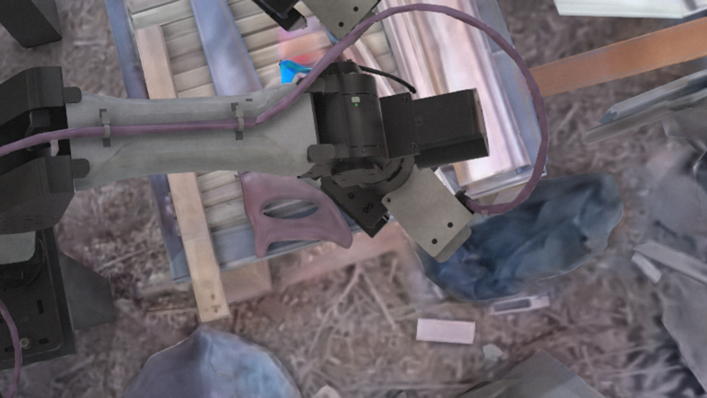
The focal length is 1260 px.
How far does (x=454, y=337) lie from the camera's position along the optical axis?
165.3cm

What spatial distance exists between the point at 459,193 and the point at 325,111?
0.702ft

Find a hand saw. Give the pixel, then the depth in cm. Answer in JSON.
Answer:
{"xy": [267, 232], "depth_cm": 129.9}

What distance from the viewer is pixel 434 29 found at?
134.1 cm

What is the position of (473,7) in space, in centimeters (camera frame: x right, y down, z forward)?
(12.8, -20.4, 134.7)

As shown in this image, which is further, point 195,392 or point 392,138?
point 195,392

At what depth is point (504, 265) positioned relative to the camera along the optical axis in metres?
1.612

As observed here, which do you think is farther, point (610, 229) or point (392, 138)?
point (610, 229)

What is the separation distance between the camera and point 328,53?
36.76 inches

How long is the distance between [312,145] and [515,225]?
2.365 ft

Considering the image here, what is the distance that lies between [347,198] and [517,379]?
0.534 metres

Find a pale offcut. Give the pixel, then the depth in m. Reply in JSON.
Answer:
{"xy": [430, 325], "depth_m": 1.654}

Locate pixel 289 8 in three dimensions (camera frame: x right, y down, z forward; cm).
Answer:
(-6.1, -18.1, 120.2)

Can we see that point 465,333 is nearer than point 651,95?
No

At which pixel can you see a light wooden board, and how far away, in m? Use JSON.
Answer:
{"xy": [183, 193], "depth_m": 1.317}

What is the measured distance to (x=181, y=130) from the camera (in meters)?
0.889

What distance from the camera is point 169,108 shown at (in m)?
0.896

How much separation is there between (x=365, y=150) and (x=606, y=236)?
0.709m

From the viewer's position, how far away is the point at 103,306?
160.4 cm

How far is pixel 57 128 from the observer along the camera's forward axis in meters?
0.877
